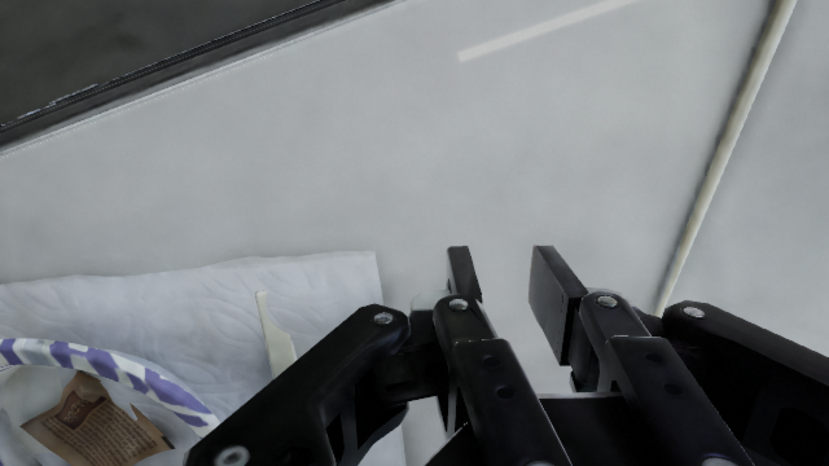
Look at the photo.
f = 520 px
the long white stick left/right from fingers (cm; positive means right) = 10.1
the brown small packet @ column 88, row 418 lateral offset from the fingertips (cm; positive means right) = -18.2
the brown small packet vertical alignment error from the gripper axis, hand camera (cm; count up as positive) = -9.8
hand lateral shift for pixel column 268, row 127 (cm; positive means right) = -8.1
